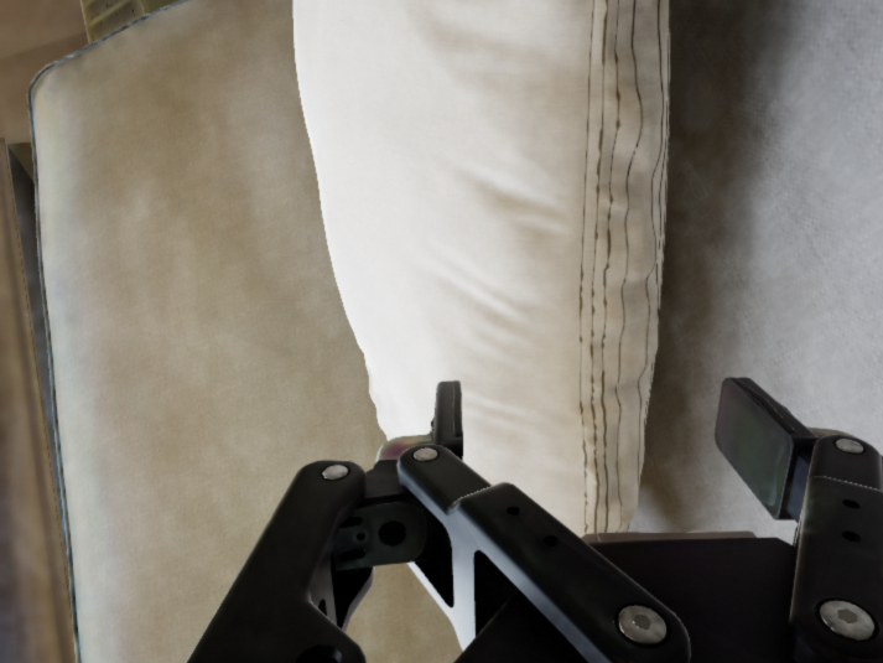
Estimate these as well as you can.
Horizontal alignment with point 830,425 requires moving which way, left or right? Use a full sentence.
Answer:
To grasp point 830,425, the jaws have to slide right.
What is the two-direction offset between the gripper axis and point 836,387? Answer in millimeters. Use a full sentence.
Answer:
The sideways and vertical offset from the gripper's axis to point 836,387 is 96 millimeters to the right and 11 millimeters down.
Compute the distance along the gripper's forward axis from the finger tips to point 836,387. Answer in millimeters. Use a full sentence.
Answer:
For the fingertips to be even with point 836,387, the arm must advance 31 millimeters.
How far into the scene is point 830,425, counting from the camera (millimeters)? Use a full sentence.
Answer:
From where the picture was taken, point 830,425 is about 213 millimeters away.
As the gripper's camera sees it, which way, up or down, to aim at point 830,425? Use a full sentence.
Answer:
Per the wrist feed, pointing the jaws at point 830,425 needs a move down.
